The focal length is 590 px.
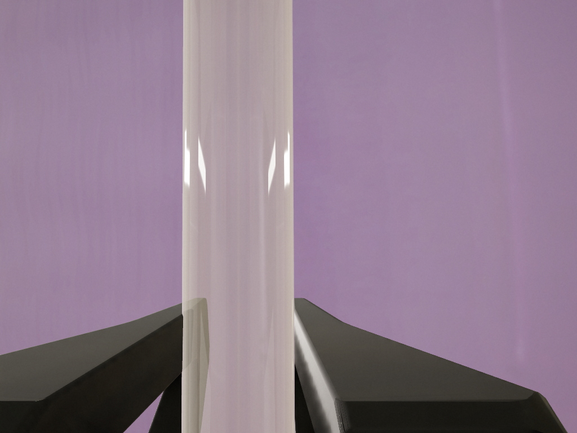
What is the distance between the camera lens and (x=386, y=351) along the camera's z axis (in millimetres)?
69

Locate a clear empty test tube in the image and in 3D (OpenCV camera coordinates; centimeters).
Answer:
(245, 312), at (-0.7, 1.5, 9.2)

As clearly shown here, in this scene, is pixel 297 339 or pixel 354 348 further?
pixel 297 339

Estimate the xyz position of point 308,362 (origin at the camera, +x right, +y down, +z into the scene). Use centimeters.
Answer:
(0.3, 1.9, 7.5)

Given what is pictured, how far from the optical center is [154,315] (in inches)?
3.82

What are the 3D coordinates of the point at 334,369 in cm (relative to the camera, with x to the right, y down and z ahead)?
(0.5, 1.6, 6.0)

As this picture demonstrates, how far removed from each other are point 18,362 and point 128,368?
0.041ft

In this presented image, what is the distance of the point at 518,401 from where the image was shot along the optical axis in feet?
0.161

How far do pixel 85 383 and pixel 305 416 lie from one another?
5.8 cm

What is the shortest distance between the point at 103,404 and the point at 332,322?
1.51 inches

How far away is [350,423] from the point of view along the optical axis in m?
0.046

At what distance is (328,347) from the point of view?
7.1 centimetres

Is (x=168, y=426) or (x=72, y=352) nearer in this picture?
(x=72, y=352)

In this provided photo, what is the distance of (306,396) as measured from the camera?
0.079 metres

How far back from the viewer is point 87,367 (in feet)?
0.199

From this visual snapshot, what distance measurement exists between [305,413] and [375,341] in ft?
0.126

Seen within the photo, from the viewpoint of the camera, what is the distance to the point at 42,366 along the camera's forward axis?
0.061 meters

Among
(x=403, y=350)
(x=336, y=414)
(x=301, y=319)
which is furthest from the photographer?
(x=301, y=319)
